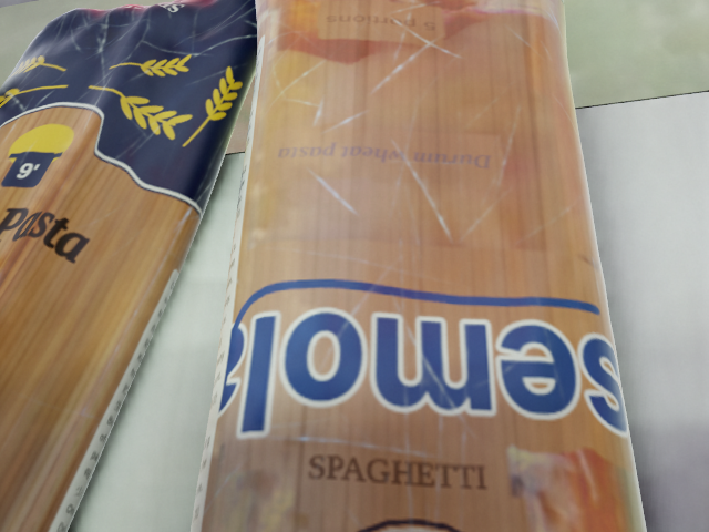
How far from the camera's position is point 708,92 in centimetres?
19.3

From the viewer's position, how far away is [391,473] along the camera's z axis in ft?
0.396

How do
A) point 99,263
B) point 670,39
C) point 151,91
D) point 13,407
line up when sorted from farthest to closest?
1. point 670,39
2. point 151,91
3. point 99,263
4. point 13,407

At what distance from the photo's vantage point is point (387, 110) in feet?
0.535

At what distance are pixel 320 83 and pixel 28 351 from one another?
79 mm

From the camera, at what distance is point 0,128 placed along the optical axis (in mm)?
209

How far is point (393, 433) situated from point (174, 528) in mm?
58

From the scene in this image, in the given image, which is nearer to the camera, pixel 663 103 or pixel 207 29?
pixel 663 103

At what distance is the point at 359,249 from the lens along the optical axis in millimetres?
143

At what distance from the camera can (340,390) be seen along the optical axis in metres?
0.128

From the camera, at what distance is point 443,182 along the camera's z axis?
0.505ft

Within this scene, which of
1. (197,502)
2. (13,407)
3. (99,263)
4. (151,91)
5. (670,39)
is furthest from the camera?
(670,39)

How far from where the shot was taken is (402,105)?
0.164 m

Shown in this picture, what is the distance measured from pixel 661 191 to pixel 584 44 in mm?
161

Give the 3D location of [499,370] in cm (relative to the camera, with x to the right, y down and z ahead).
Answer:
(2.3, 1.6, 13.2)

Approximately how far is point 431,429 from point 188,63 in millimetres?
130

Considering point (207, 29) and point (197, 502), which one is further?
point (207, 29)

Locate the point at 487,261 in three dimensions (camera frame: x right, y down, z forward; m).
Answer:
(0.023, -0.001, 0.144)

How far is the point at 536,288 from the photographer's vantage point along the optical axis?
14.1 centimetres

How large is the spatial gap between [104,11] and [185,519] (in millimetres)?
143

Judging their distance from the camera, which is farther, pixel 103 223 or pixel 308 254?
pixel 103 223

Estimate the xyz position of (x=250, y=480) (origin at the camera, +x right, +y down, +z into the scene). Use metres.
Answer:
(-0.015, 0.030, 0.120)

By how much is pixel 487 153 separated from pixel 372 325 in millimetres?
44
